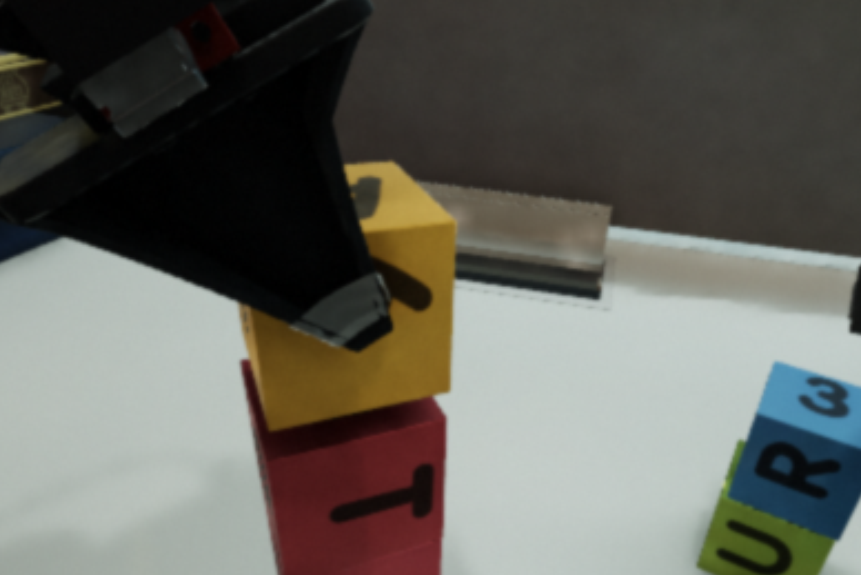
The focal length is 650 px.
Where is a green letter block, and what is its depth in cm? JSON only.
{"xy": [795, 565], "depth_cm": 30.3}
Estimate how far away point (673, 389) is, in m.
0.466
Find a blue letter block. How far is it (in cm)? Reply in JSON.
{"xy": [808, 485], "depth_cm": 28.3}
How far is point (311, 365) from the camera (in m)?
0.158
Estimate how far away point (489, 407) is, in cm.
43.6
